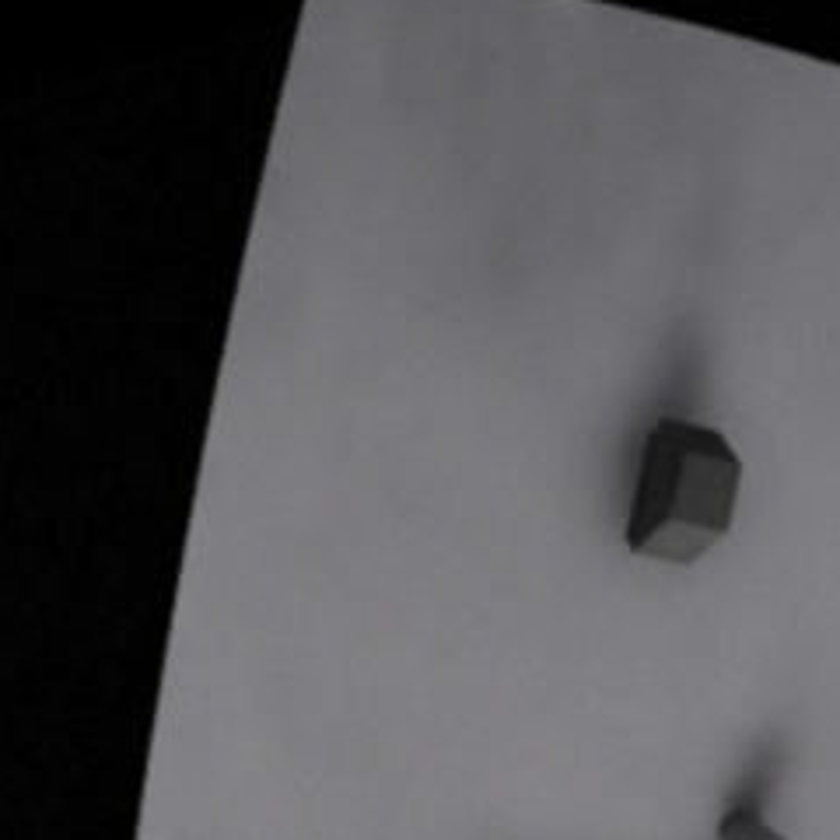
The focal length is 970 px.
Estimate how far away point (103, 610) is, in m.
0.158
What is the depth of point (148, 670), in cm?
15.7
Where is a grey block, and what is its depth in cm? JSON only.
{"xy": [691, 498], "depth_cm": 12.7}
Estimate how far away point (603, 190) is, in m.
0.157
